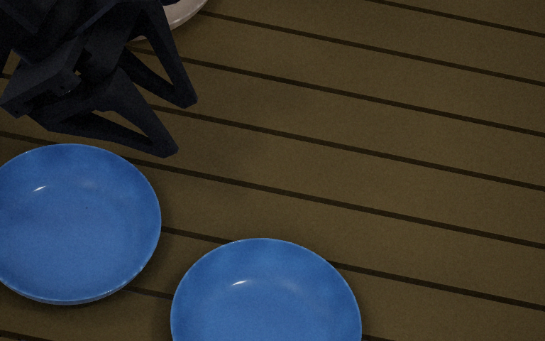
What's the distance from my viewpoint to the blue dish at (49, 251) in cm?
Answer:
The blue dish at (49, 251) lies at roughly 87 centimeters from the camera.
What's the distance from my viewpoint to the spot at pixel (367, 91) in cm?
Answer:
The spot at pixel (367, 91) lies at roughly 100 centimeters from the camera.
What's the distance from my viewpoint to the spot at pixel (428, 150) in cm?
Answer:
The spot at pixel (428, 150) lies at roughly 97 centimeters from the camera.
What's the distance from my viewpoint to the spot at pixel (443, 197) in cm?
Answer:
The spot at pixel (443, 197) lies at roughly 94 centimeters from the camera.
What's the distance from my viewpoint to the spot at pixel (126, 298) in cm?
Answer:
The spot at pixel (126, 298) lies at roughly 86 centimeters from the camera.
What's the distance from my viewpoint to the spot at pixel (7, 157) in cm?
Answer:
The spot at pixel (7, 157) lies at roughly 92 centimeters from the camera.
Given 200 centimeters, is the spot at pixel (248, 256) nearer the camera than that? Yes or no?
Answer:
Yes.
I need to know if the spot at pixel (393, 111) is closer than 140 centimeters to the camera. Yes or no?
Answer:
Yes.
